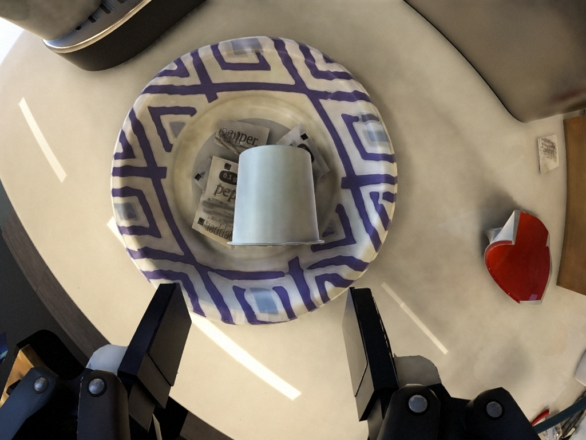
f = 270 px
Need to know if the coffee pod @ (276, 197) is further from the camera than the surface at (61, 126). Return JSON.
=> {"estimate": false}
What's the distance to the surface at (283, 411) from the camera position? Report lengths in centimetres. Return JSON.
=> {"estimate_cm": 17.6}
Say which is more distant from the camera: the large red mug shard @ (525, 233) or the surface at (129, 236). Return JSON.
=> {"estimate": "large red mug shard @ (525, 233)"}
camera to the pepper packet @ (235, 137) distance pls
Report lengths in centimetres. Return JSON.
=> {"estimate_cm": 15.3}
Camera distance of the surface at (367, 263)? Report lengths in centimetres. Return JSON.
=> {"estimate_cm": 12.8}
